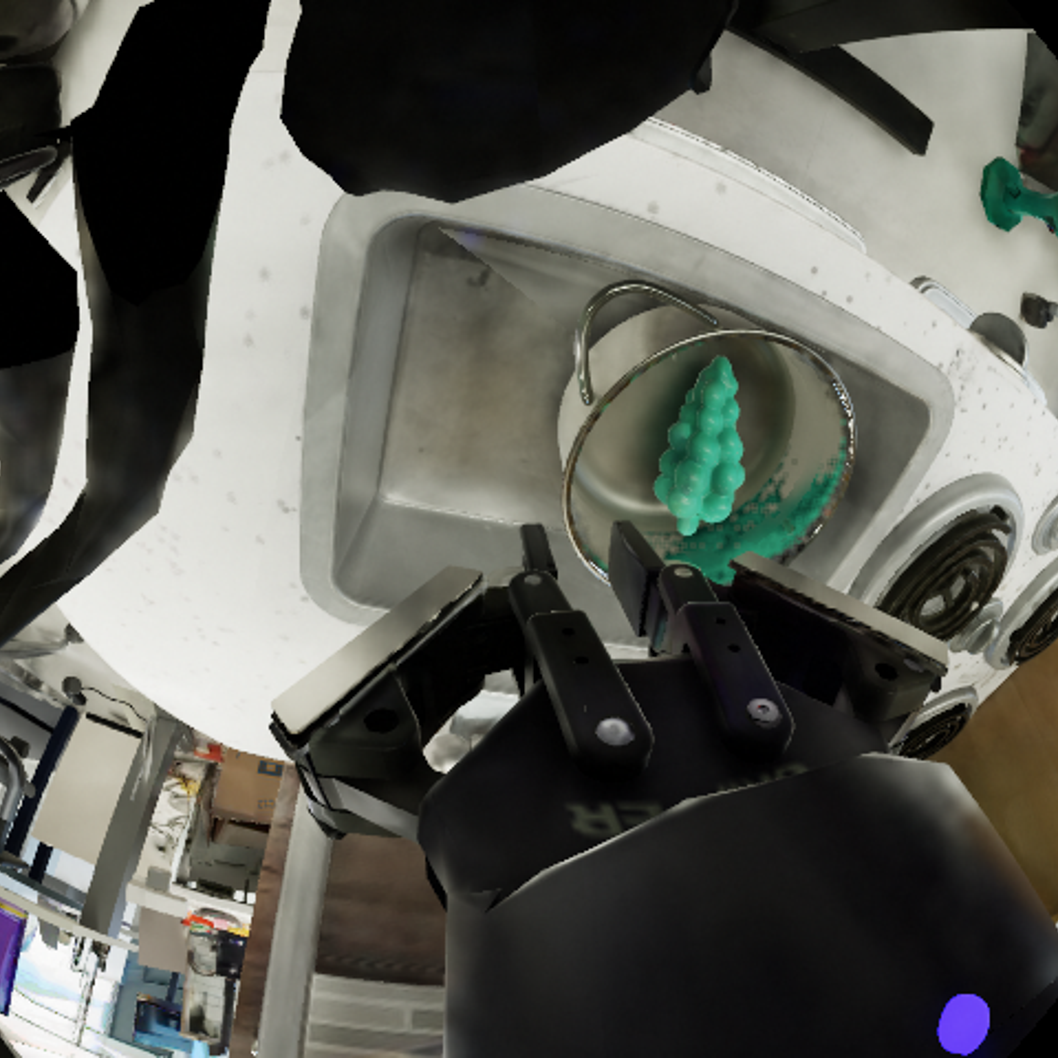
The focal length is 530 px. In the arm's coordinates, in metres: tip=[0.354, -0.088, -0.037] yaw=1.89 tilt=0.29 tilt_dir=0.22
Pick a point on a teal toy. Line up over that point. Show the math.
Teal toy: pixel (708, 452)
Going straight down, the gripper lands at: (565, 499)
Offset right in the picture: about 0.066 m
Offset up in the picture: about 0.006 m
Picture right, in the arm's axes = (cos(yaw), sin(yaw)) = (cos(1.89), sin(1.89)) = (-0.314, 0.949)
Picture up, in the arm's axes = (-sin(yaw), cos(yaw)) = (-0.949, -0.314)
Move = offset right * picture right + offset up * picture up = 0.066 * (-0.314, 0.949) + 0.006 * (-0.949, -0.314) = (-0.026, 0.061) m
Target = tip + move = (0.354, -0.088) + (-0.026, 0.061) = (0.328, -0.027) m
Length of the move = sqrt((-0.026)^2 + 0.061^2) = 0.066 m
Lined up before moving (within 0.02 m)? 0.066 >= 0.02, so no
